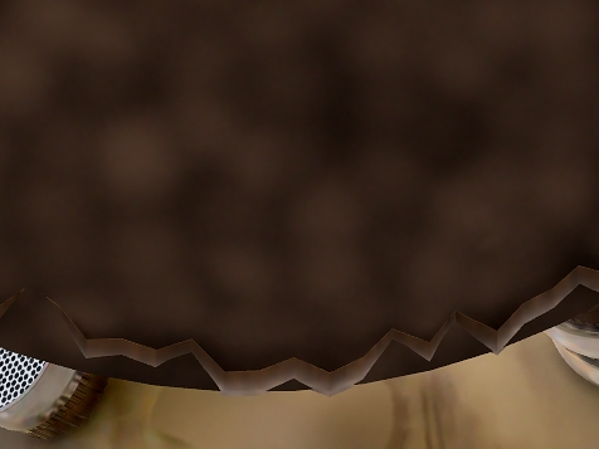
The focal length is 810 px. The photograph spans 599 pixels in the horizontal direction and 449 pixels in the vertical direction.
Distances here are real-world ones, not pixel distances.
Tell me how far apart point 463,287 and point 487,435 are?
0.428 m

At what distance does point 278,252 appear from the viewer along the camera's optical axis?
0.048m

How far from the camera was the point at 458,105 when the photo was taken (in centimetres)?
4.8

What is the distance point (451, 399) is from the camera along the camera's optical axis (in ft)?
1.549

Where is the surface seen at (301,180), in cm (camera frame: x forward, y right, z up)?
(4.8, 0.0, 0.3)

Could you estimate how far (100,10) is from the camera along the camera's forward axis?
4.6cm

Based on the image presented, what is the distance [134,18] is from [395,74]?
15 millimetres

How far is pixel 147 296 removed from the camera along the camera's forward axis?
4.9 cm

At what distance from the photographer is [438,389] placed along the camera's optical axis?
1.570 feet

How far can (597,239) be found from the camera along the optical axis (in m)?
0.051

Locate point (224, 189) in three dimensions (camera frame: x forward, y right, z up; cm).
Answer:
(4.8, -0.4, 0.2)

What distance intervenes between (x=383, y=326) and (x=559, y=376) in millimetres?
432

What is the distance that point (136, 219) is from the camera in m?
0.048

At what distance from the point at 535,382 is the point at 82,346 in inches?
17.30

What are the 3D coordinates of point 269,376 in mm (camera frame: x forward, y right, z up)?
(51, -2, -9)

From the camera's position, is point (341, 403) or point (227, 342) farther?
point (341, 403)

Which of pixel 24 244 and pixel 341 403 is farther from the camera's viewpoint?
pixel 341 403

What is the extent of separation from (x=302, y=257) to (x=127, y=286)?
0.035ft

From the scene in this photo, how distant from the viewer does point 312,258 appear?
0.160ft

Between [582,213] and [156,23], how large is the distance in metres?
0.028

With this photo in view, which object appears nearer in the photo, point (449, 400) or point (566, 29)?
point (566, 29)
